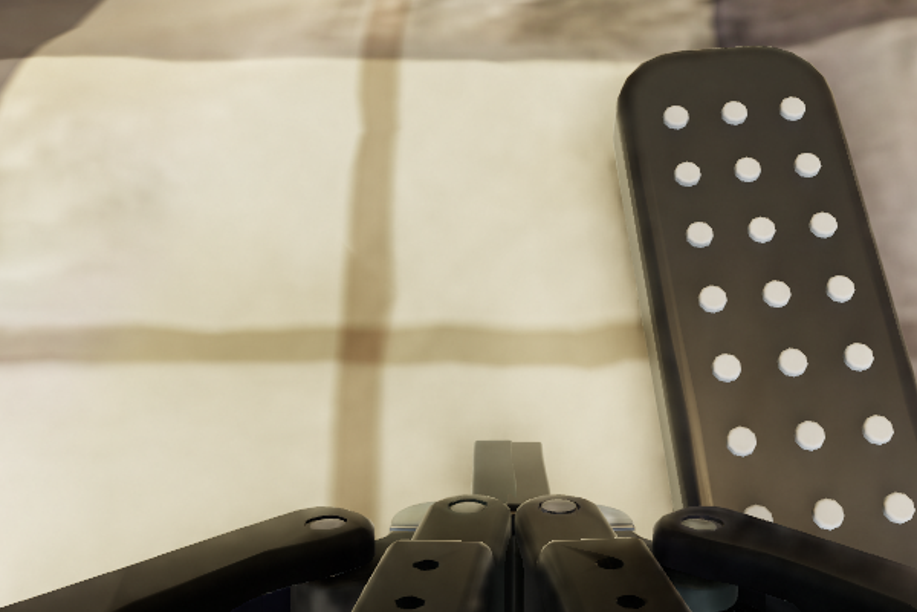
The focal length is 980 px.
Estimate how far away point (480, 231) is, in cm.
21.3
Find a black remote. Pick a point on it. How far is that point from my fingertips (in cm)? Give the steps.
Where the fingertips would meet: pixel (510, 495), depth ≈ 18.0 cm
Black remote: pixel (709, 248), depth ≈ 18.8 cm
Ahead = object depth - fingertip depth = 18.8 - 18.0 = 0.8 cm
Right of the fingertips ≈ 3.8 cm
Down from the fingertips ≈ -4.6 cm
Distance = √(ahead² + right² + down²) = √(0.8² + 3.8² + (-4.6)²) = 6.0 cm
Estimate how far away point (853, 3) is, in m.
0.234
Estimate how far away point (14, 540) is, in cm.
17.6
